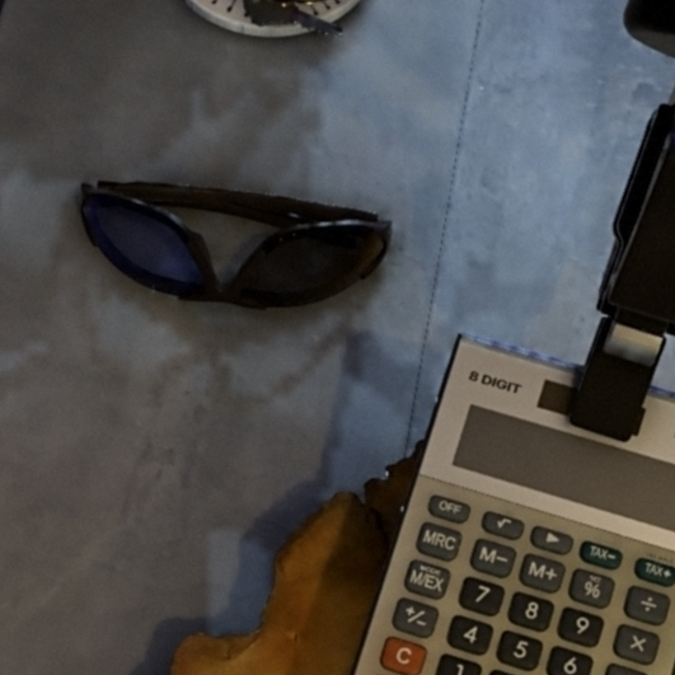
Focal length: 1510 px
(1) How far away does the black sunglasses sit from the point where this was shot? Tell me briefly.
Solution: The camera is 0.635 meters from the black sunglasses.
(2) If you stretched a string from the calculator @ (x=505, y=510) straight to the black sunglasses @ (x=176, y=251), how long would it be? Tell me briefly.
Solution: Best guess: 0.201 meters.
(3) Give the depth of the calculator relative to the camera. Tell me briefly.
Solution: That's 0.513 meters.
